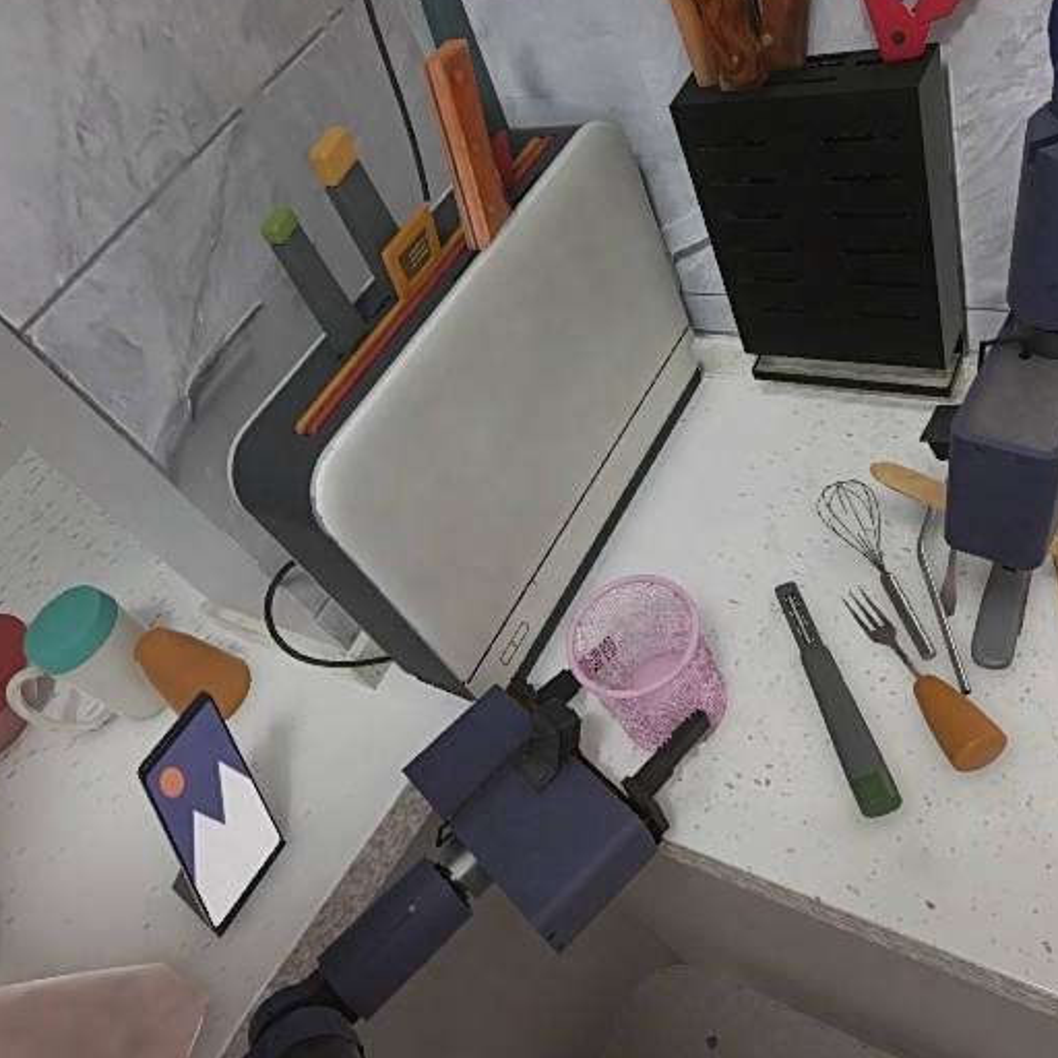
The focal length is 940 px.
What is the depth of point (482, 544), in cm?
62.5
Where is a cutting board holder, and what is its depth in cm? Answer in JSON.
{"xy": [573, 389], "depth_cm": 67.6}
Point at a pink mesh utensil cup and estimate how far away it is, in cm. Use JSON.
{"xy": [656, 674], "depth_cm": 66.1}
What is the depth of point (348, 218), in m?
0.55
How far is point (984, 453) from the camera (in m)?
0.40
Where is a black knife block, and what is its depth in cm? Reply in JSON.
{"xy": [916, 339], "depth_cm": 64.0}
